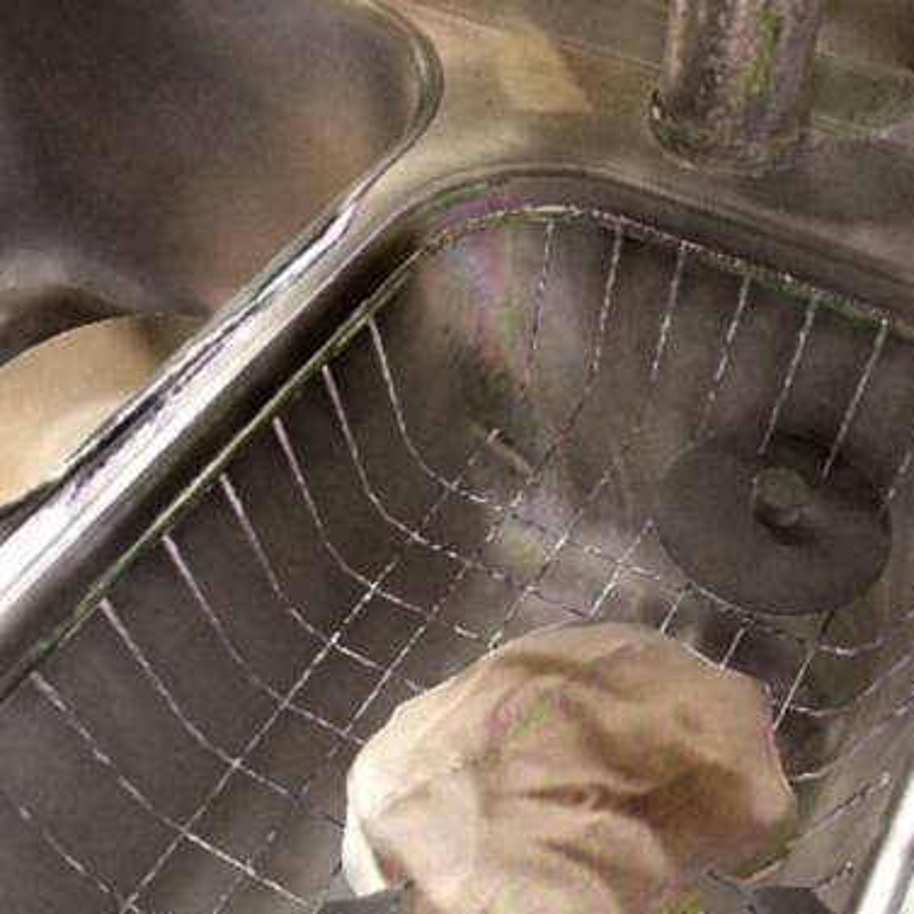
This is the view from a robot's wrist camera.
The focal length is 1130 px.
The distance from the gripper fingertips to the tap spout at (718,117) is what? 24.5 centimeters in a straight line.
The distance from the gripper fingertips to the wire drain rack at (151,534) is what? 13.6 centimeters in a straight line.
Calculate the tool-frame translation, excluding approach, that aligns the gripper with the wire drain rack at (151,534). Move the gripper 9.9 centimeters to the left and 7.2 centimeters up.
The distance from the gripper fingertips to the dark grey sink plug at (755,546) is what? 16.3 centimeters in a straight line.
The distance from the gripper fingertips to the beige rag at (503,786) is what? 7.0 centimeters in a straight line.
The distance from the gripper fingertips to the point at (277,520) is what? 16.7 centimeters in a straight line.
